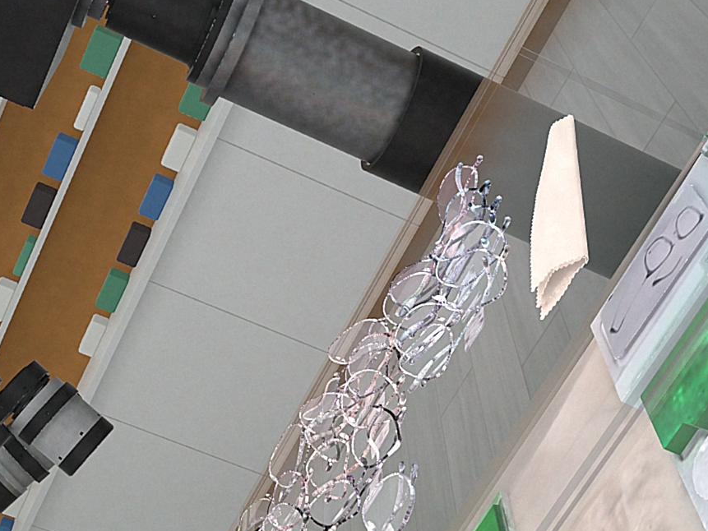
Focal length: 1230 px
**Question:** Which would the camera see as farther away: the beige cleaning cloth at column 560, row 213 or the point at column 160, row 33?
**Answer:** the point at column 160, row 33

**Question:** Which of these is closer to the viewer: the point at column 38, row 451 or the silver folded eyeglasses at column 484, row 271?
**Answer:** the silver folded eyeglasses at column 484, row 271

**Question:** From the camera, how far is the point at column 245, row 34? No need to be exact.
**Answer:** 1.3 metres

**Question:** How far from the camera would you say the point at column 316, row 126 is? No need to be exact.
**Answer:** 1.4 metres

**Question:** distance from camera to the point at column 224, row 92? No need to be exact.
**Answer:** 1.3 metres

